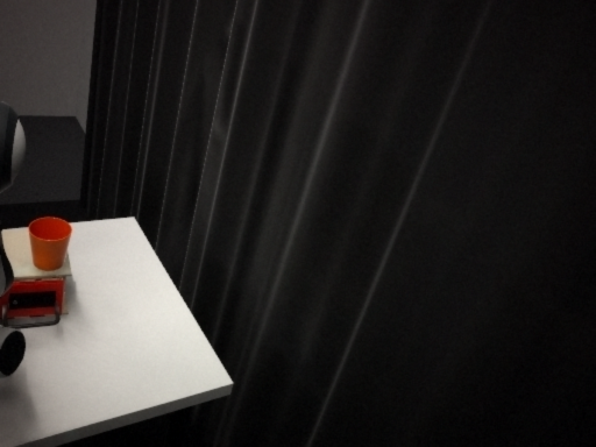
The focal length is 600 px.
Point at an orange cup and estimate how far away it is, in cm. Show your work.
Location: (44, 247)
Edges: (50, 217), (50, 271)
Apparent size = 271 − 217 = 54 px
Physical size ≈ 10.5 cm
Distance = focal length × physical size ÷ apparent size = 600 × 10.5 ÷ 54 = 116.7 cm
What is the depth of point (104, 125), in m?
2.511
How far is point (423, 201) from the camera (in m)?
0.974
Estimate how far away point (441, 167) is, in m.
0.937
